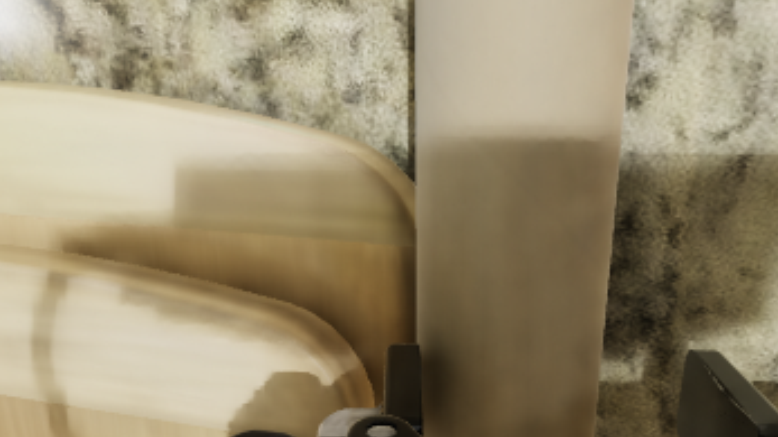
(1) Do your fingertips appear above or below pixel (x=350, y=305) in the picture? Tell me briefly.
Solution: The fingertips appear below pixel (x=350, y=305) in the picture.
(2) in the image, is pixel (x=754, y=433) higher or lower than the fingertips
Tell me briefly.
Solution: Pixel (x=754, y=433) is lower in the image.
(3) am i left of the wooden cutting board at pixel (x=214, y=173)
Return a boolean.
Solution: False
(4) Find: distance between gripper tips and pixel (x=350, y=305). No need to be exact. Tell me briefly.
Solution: My estimate: 5 cm.
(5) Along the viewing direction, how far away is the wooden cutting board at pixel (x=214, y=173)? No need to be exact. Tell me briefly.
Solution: About 19 cm from the camera.
